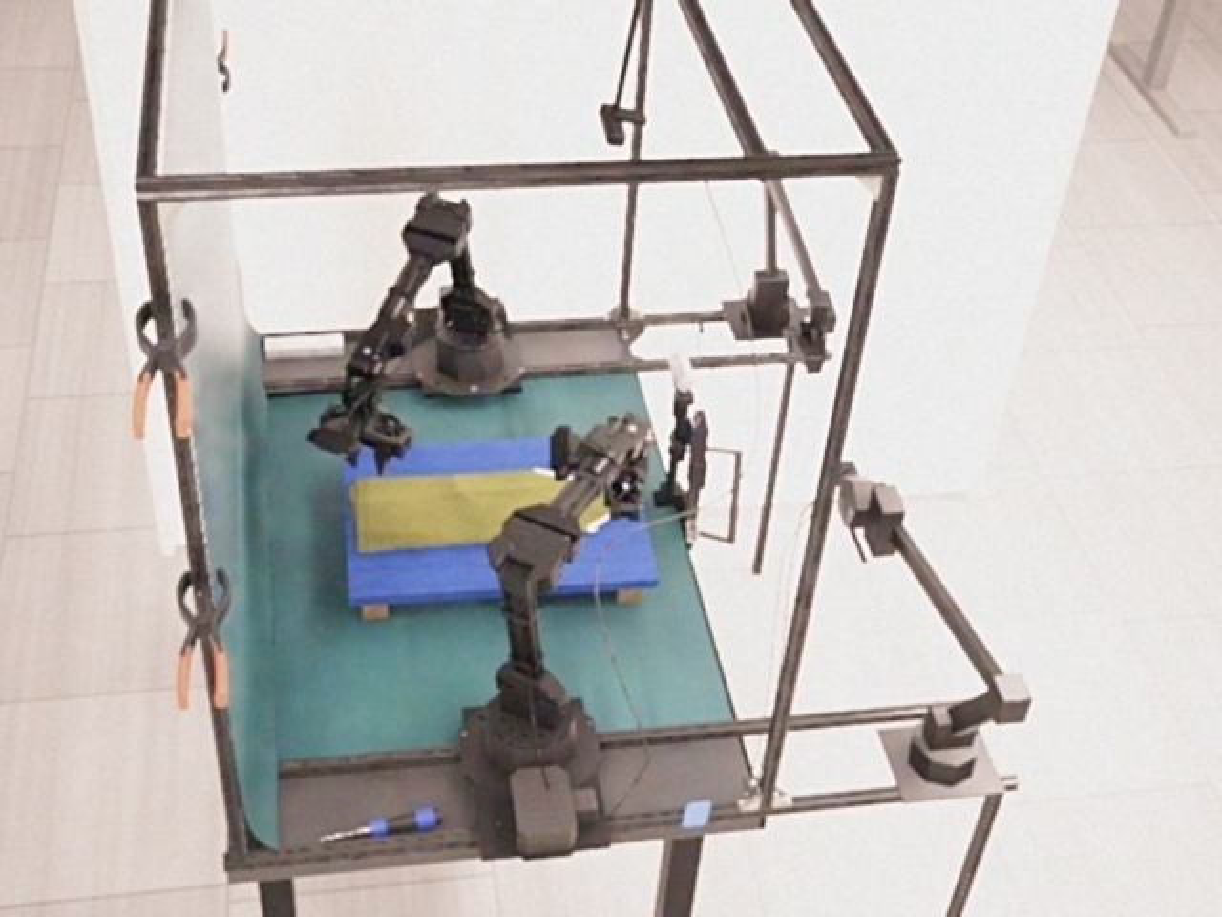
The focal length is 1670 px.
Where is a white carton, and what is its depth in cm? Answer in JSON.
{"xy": [291, 346], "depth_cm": 316.6}
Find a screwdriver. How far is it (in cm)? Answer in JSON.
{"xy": [428, 814], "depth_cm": 236.7}
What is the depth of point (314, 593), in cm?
271.5
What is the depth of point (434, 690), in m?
2.574
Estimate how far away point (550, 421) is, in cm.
308.1
